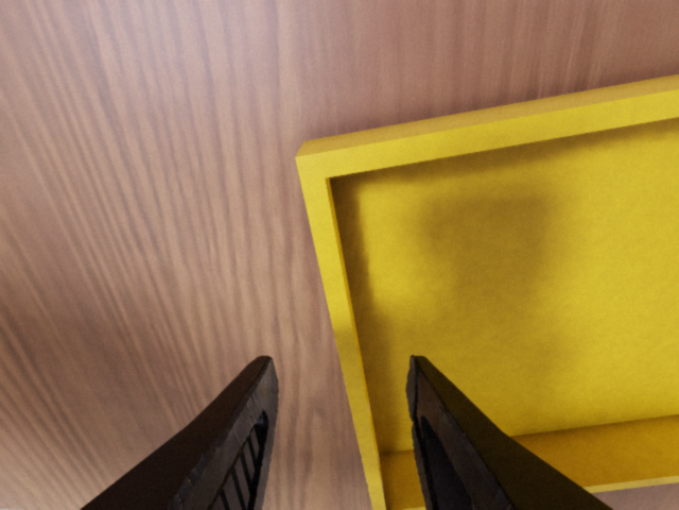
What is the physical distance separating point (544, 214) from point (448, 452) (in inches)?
4.99

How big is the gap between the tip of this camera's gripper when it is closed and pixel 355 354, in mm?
41

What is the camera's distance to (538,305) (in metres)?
0.170

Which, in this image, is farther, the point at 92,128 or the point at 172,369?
the point at 172,369

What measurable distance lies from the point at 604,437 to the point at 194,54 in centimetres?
31.6

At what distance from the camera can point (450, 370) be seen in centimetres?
19.0

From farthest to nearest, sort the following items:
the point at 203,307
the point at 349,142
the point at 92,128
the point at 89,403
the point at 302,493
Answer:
the point at 302,493 → the point at 89,403 → the point at 203,307 → the point at 92,128 → the point at 349,142

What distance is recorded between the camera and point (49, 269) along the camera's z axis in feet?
0.516

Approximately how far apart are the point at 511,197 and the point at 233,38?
0.131m

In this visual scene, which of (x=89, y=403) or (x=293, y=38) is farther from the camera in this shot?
(x=89, y=403)

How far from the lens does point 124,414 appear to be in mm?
206

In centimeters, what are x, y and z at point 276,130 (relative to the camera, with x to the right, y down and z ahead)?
(-2.6, -5.2, 13.2)

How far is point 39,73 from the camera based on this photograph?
0.120 meters

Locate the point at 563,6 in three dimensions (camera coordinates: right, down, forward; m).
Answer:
(0.082, -0.091, 0.116)

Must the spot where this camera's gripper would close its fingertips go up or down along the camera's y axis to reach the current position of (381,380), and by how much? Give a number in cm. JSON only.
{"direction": "down", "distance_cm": 4.1}

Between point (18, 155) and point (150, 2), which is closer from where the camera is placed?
point (150, 2)

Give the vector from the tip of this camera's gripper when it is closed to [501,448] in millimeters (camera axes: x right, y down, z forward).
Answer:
(26, -3, -42)

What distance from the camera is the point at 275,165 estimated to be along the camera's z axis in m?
0.138

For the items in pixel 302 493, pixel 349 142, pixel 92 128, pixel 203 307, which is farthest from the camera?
pixel 302 493

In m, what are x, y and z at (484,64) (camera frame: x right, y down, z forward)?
(0.056, -0.074, 0.123)

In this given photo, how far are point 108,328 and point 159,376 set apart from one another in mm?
41

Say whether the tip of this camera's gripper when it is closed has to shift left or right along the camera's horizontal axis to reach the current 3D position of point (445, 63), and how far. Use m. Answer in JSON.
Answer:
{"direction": "right", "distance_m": 0.040}

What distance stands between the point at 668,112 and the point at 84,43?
19.8 cm

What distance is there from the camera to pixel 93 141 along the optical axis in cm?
13.2

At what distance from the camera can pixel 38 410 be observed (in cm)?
20.2

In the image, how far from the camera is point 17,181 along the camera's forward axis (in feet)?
0.452

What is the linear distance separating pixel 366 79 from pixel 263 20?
42 mm
